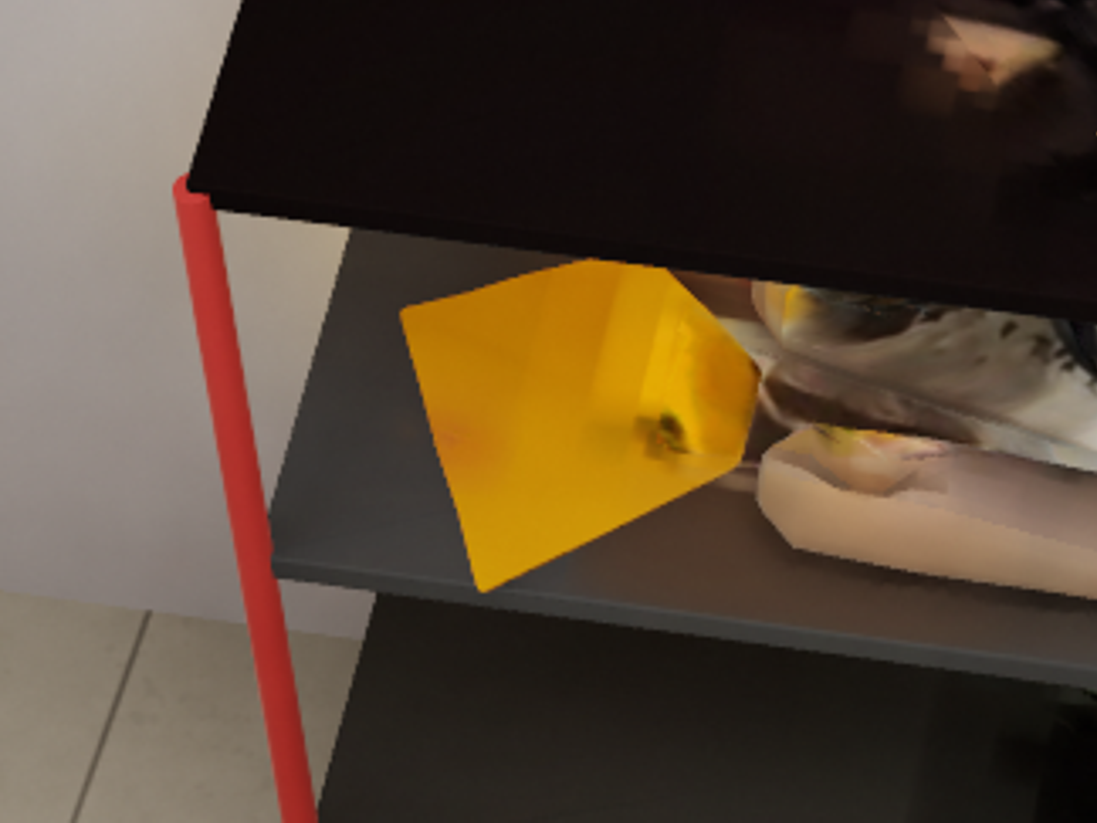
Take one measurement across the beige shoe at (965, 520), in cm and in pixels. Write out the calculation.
Physical span ≈ 7.7 cm
Opposite edges: (956, 578), (978, 447)
Span in the image = √((978 - 956)² + (578 - 447)²) = 133 px
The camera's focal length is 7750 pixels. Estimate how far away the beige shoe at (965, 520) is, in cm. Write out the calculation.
Depth = focal length × physical span / span in the image = 7750 × 7.7 / 133 = 448.7 cm
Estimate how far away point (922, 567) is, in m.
4.352
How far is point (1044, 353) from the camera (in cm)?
442.8
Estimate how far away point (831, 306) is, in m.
4.442
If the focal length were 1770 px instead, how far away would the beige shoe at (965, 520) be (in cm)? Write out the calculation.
Depth = focal length × physical span / span in the image = 1770 × 7.7 / 133 = 102.5 cm
